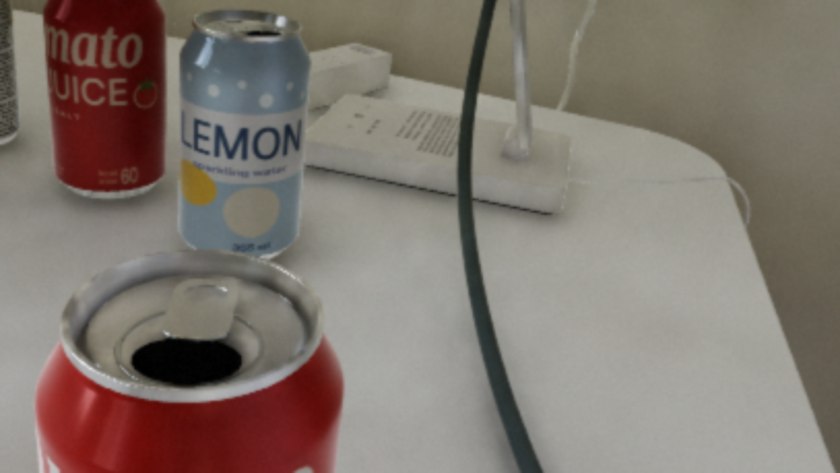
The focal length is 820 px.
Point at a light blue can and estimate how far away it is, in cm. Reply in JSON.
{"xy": [246, 133], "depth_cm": 39.8}
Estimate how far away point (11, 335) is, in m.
0.36
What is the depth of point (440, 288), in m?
0.43
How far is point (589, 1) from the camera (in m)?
0.71
